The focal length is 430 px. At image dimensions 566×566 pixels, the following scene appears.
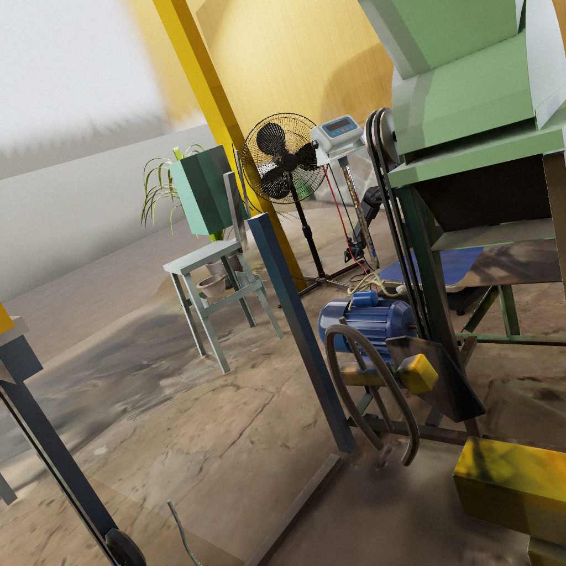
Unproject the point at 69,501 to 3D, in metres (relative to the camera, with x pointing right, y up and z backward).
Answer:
(-0.405, -0.415, -0.814)

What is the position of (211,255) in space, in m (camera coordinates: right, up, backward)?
(-0.338, 0.133, -2.038)

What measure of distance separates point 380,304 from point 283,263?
14.26 inches

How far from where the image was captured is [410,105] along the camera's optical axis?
2.681ft

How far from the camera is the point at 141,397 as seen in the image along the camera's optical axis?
2201mm

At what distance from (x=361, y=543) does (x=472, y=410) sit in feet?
1.415

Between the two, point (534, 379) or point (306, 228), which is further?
point (306, 228)

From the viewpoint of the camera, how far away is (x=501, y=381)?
1372 mm

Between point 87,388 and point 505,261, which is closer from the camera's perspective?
point 505,261

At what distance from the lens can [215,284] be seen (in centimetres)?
217.8

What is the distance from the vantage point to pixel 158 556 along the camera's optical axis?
1218 mm

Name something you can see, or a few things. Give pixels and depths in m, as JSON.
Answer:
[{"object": "standing fan", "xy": [276, 185], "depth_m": 2.526}, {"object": "display stand", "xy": [342, 128], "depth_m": 2.113}, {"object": "tall plant", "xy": [170, 179], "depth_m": 3.433}]

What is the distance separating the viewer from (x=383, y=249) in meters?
3.050

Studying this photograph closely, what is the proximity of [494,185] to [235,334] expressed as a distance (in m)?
1.913

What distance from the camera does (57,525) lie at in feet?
4.928

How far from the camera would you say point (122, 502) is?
1.492 m

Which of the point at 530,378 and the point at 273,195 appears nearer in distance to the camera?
the point at 530,378

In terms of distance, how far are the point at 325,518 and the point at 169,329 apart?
2177 mm
